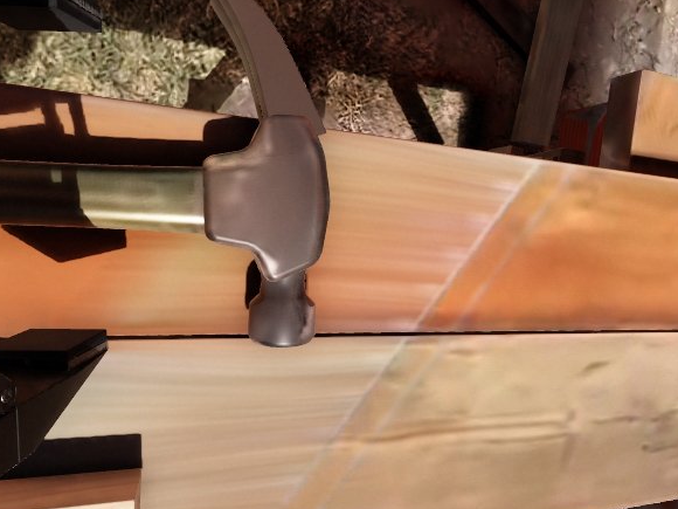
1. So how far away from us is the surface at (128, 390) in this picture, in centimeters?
19 cm
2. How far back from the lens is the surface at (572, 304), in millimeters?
253 mm
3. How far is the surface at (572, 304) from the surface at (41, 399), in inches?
10 in
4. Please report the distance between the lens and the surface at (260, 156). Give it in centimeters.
17 cm
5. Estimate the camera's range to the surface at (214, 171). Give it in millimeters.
161 mm
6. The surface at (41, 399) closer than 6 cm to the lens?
No
